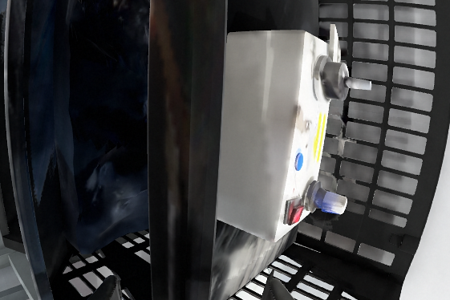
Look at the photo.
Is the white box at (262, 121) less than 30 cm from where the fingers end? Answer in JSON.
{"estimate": true}
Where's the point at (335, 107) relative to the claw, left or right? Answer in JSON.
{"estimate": "right"}
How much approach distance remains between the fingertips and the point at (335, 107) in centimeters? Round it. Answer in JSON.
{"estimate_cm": 30}
